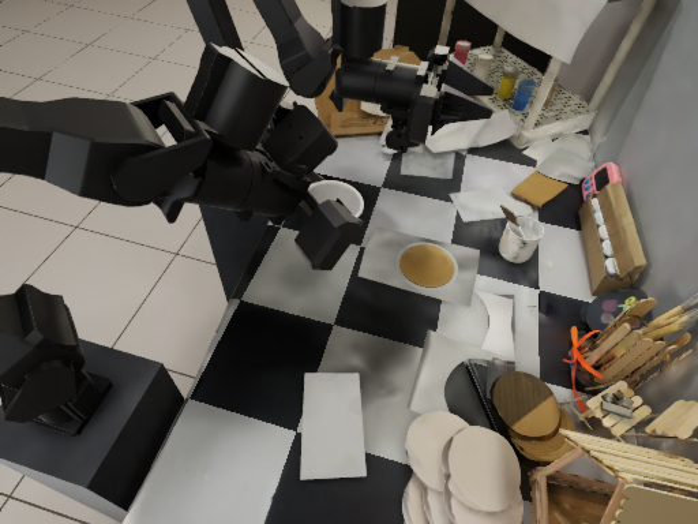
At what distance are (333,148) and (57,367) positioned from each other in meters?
0.31

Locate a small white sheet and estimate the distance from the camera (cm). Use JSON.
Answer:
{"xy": [325, 419], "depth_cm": 47.5}

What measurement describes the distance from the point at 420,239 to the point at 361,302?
0.485ft

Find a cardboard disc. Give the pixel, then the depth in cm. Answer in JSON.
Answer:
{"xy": [520, 389], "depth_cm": 49.4}

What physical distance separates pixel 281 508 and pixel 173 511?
0.336ft

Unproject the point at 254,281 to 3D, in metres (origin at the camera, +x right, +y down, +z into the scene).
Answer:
(-0.130, 0.027, 0.594)

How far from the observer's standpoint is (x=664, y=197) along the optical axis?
56.6 cm

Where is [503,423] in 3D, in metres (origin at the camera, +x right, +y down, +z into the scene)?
(0.173, 0.181, 0.485)

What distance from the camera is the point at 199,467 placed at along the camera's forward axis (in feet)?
1.45

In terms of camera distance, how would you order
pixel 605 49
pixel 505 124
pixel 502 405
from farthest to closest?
pixel 605 49 → pixel 505 124 → pixel 502 405

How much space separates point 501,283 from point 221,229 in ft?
1.68

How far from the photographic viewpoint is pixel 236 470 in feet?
1.45

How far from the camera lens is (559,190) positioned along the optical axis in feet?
2.44

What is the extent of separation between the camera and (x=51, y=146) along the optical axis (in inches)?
10.93

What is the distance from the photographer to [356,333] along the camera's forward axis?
550mm

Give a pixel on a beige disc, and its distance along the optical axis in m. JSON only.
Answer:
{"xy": [423, 460], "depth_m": 0.438}

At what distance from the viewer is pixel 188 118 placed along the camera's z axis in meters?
0.33

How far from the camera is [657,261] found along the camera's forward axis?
21.52 inches

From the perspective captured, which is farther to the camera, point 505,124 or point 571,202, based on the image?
point 505,124

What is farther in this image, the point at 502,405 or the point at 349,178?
the point at 349,178
